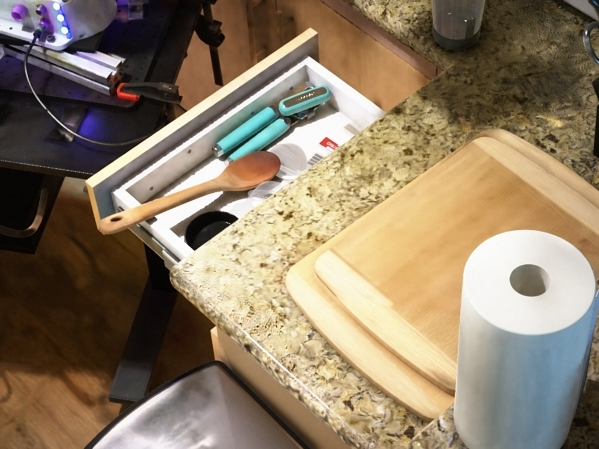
how far away is the wooden spoon at column 255, row 166 from the camera in this shot
Report lengths in metres. No need to be exact. Leave out the unit.
2.3

how far away is the paper towel roll at column 518, row 340 from the camera in this shot
Report lengths in metres. No need to be exact. Leave out the unit.
1.5

how far away is pixel column 444, row 42 from the camera in this shot
Report lengths in metres. No need to be exact. Leave out the unit.
2.2

how far away is pixel column 440, row 295 from the camera in this shot
Report lengths in metres. No need to be exact. Leave out the unit.
1.9

how far away is pixel column 112, row 280 from the camera in this shot
Report lengths in metres. No need to be exact. Leave out the unit.
3.1

